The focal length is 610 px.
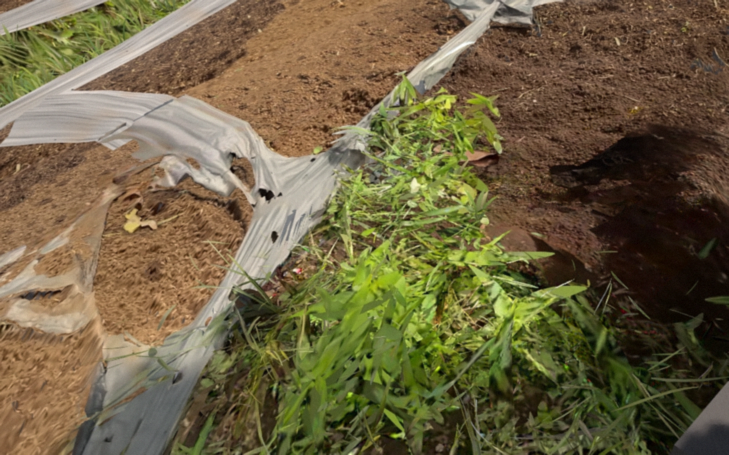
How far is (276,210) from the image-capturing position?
0.653m

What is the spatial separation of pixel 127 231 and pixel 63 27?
1080 millimetres

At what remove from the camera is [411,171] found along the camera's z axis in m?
0.663

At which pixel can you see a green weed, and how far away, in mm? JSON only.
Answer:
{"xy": [365, 133], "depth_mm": 691}

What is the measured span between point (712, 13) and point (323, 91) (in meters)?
0.594

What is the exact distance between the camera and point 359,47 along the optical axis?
1.004m

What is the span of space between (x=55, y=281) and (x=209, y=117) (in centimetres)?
31.8

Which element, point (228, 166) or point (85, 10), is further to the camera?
point (85, 10)

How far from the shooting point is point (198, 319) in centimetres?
54.8

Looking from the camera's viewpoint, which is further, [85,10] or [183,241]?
[85,10]

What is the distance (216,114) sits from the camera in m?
0.846

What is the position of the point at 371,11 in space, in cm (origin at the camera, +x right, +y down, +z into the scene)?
(1.2, -39.5, 111.3)

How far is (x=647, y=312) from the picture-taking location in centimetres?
54.5

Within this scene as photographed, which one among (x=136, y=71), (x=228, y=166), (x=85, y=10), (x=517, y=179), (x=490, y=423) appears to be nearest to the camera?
(x=490, y=423)

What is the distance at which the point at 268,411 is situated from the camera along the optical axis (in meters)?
0.477

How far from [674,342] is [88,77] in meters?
0.990

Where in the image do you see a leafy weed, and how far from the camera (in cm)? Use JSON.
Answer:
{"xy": [433, 115], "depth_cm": 70.5}

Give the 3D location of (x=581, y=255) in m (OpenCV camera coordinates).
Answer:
(0.207, 0.027, 0.581)

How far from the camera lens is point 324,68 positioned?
3.135 ft
